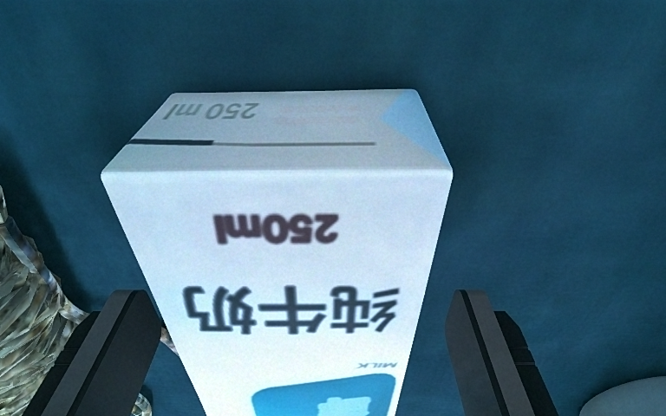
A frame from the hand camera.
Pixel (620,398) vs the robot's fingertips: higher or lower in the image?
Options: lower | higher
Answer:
lower
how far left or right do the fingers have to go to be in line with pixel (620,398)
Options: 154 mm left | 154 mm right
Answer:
154 mm right
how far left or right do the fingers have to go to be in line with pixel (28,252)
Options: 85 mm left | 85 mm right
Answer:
85 mm left
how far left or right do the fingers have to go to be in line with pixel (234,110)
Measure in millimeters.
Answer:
14 mm left.
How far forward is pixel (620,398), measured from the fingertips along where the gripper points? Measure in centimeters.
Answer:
1.6 cm.
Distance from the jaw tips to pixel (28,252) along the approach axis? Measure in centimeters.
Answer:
0.9 cm.
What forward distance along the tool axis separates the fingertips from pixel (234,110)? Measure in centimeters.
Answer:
1.1 cm.
